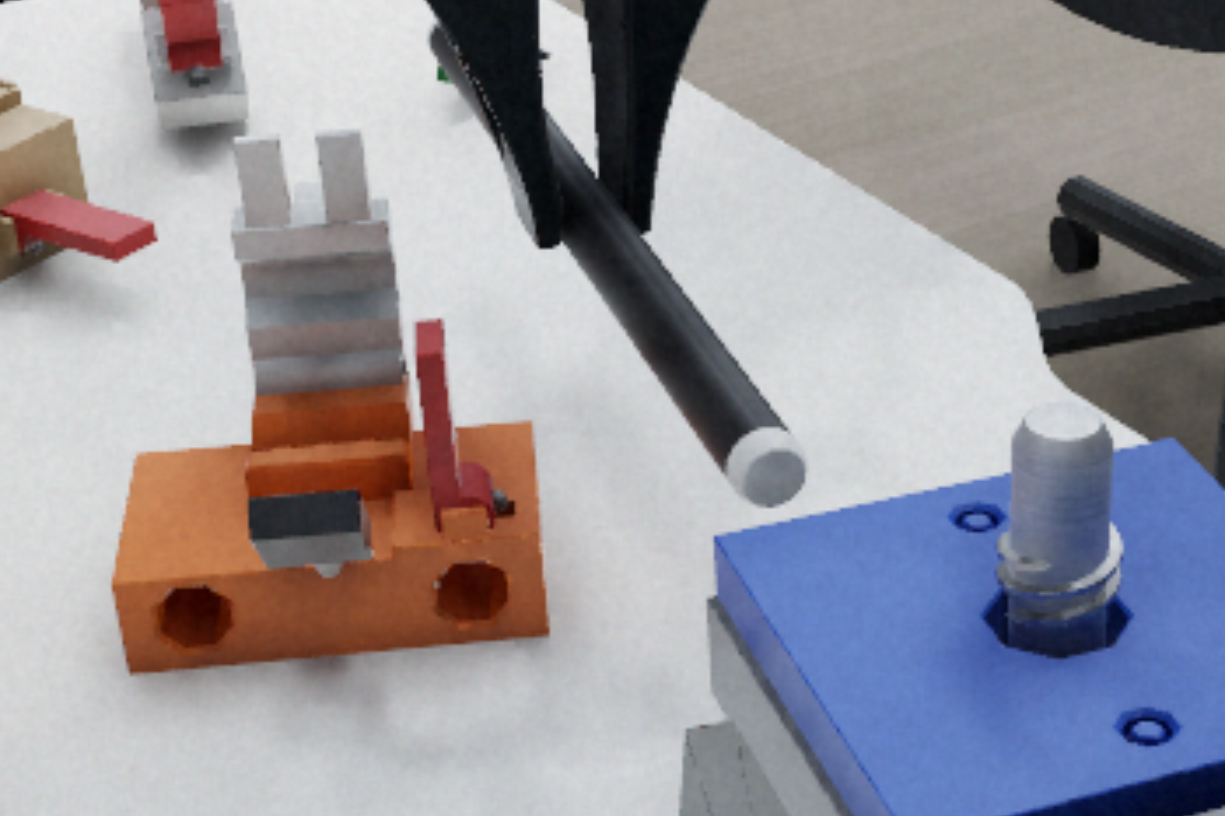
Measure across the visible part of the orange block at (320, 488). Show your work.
Actual size ≈ 10.8 cm
Edges: (294, 196), (336, 654)
Size in the image = √((336 − 294)² + (654 − 196)²) = 460 px
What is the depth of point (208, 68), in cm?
79.9
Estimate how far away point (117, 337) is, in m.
0.703
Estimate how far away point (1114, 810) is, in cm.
38.2
